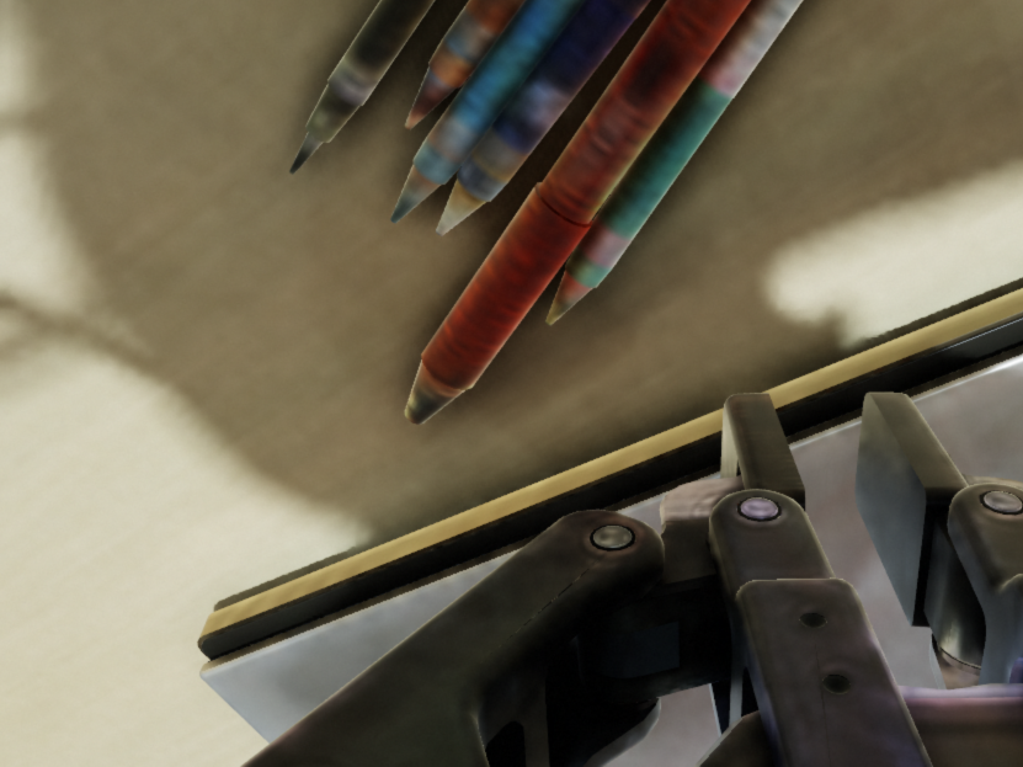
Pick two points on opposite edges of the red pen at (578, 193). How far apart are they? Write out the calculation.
Physical span ~ 1.2 cm
Edges: (548, 172), (599, 208)
Apparent span = sqrt((599 - 548)**2 + (208 - 172)**2) = 62 px
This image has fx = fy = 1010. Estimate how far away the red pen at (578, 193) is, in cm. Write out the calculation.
Distance from the camera = focal length * physical span / apparent span = 1010 * 1.2 / 62 = 19.5 cm
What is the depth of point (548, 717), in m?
0.123
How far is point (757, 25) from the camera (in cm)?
18.0
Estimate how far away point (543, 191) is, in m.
0.195
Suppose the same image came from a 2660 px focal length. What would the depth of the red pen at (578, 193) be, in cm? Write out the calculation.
Distance from the camera = focal length * physical span / apparent span = 2660 * 1.2 / 62 = 51.5 cm
